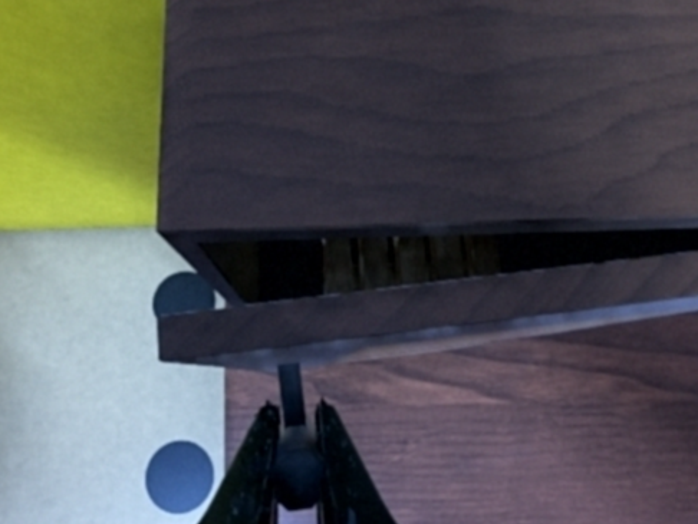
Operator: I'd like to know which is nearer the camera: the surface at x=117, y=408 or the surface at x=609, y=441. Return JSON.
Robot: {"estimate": "surface at x=117, y=408"}
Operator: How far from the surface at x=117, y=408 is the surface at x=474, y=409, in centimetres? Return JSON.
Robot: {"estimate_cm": 19.3}
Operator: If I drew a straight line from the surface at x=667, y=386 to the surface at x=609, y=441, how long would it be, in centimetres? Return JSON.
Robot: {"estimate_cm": 4.6}
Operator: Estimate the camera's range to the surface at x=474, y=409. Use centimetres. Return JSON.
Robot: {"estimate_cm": 22.2}
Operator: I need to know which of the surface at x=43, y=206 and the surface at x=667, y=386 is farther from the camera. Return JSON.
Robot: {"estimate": "surface at x=667, y=386"}
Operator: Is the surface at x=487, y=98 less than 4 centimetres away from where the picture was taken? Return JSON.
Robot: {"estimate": false}
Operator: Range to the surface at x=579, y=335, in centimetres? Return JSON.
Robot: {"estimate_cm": 24.2}
